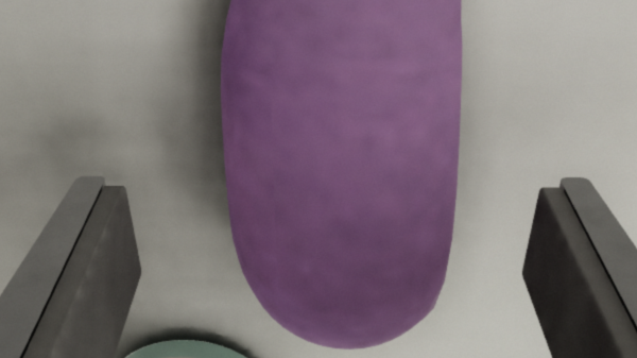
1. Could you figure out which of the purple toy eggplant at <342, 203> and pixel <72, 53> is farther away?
pixel <72, 53>
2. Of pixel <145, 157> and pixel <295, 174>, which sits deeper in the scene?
pixel <145, 157>
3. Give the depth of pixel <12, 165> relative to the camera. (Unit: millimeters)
142 mm
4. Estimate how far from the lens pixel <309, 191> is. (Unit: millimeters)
95 mm
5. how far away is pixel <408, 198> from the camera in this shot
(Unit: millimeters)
96 mm
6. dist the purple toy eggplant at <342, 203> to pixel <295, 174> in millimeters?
8 mm
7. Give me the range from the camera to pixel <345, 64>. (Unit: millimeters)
89 mm
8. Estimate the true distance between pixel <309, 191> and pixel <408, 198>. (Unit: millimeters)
14 mm
